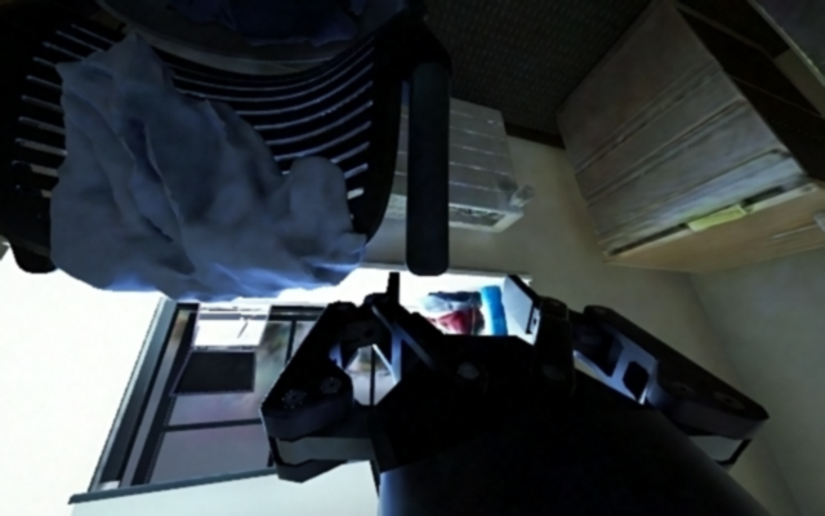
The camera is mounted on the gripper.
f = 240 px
### Could you work out how far sideways the hand has to go to line up with the blue grey cloth at [175, 228] (centimeters)? Count right as positive.
-30.3

### By how much, and which way, is pixel [101, 176] off to the side of the gripper (centimeters)? Count right as positive.
-36.9

### Current distance from fingertips to pixel [321, 181] (centimeters)?
19.4

### Distance from the end of the fingers to pixel [96, 219], please. [centimeters]
38.2

### Estimate the vertical offset, in the gripper frame, from the end-effector axis to pixel [101, 176]. [centimeters] Count up as positive.
6.9

